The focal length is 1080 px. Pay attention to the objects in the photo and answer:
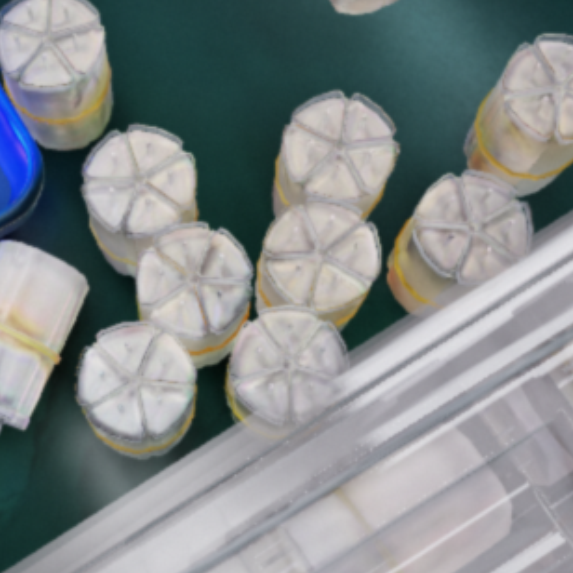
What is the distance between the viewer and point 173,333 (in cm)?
35.4

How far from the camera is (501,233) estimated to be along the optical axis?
14.88 inches

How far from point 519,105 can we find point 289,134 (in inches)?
3.20

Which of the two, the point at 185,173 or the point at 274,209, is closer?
the point at 185,173

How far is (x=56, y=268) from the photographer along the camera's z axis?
379mm

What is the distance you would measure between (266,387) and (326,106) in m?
0.102

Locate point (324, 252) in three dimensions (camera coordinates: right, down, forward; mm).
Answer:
(13, -12, 370)

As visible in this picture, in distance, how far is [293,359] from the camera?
0.359m

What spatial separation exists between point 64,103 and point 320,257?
0.109m

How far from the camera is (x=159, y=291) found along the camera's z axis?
0.362 m

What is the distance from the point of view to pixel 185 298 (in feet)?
1.187

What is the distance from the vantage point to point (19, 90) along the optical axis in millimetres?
386

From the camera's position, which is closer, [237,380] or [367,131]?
[237,380]

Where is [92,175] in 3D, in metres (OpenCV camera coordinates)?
(-0.067, -0.038, 0.371)

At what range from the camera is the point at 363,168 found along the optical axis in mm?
380

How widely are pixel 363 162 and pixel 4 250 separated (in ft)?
0.427
